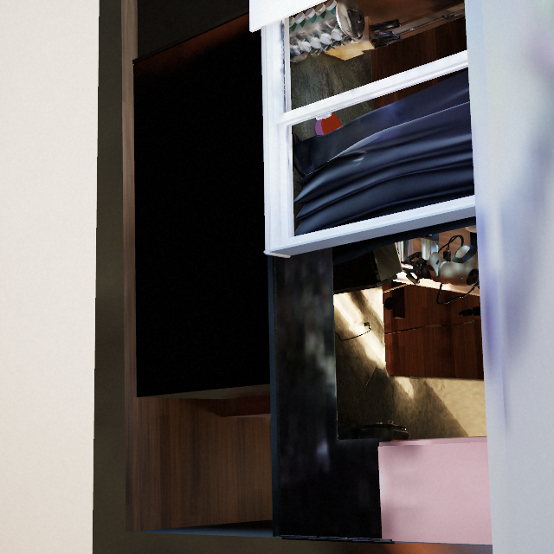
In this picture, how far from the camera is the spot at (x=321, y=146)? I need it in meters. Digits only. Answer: 4.35
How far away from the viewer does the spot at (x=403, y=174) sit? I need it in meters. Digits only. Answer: 3.92
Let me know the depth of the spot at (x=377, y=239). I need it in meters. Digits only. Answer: 3.98
